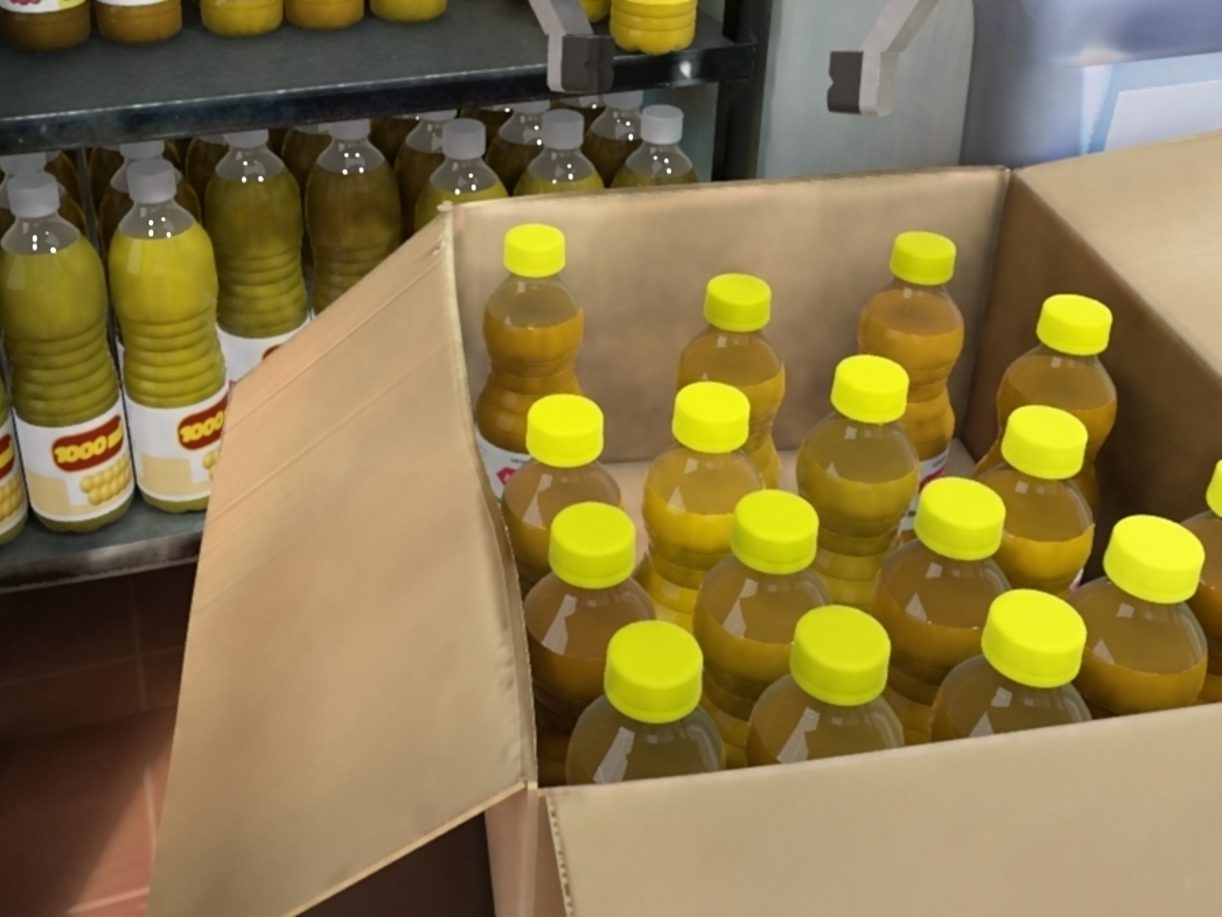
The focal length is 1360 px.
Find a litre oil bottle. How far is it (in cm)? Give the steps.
Position in the image: (64, 466)
Edge pixels: (11, 380), (113, 363)
Size in the image = √((113 − 11)² + (380 − 363)²) = 103 px
Physical size ≈ 7.4 cm
Depth = focal length × physical size / size in the image = 1360 × 7.4 / 103 = 97.7 cm
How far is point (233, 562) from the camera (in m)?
0.637
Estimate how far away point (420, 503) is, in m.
0.570
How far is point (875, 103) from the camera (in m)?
0.379
